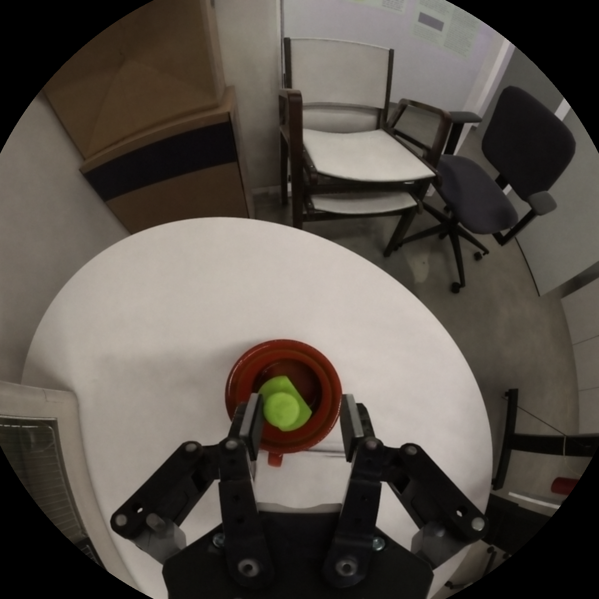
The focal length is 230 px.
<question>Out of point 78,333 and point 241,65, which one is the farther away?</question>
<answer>Point 241,65</answer>
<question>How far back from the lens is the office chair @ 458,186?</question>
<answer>74.0 cm</answer>
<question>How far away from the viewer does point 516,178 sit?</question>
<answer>66.0 cm</answer>
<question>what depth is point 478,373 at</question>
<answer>93.8 cm</answer>
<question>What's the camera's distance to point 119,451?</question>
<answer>19.4 cm</answer>
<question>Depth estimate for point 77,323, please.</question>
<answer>25.6 cm</answer>
